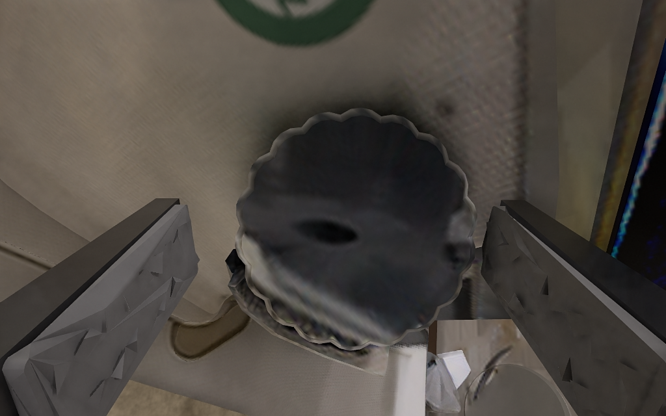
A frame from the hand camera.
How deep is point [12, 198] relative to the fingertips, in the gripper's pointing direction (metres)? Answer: 0.042 metres
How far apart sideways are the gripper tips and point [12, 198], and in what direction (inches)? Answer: Left: 4.0 inches
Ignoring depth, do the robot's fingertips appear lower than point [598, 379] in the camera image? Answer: No
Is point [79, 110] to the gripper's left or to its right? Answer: Left
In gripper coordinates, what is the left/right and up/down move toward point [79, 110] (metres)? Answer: Left: 0.067 metres, up: 0.020 metres
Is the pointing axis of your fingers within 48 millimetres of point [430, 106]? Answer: Yes
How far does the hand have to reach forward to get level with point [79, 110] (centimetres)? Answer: 3.3 centimetres
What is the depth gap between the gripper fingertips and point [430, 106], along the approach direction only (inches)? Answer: 0.4 inches
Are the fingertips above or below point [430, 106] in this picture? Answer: Below
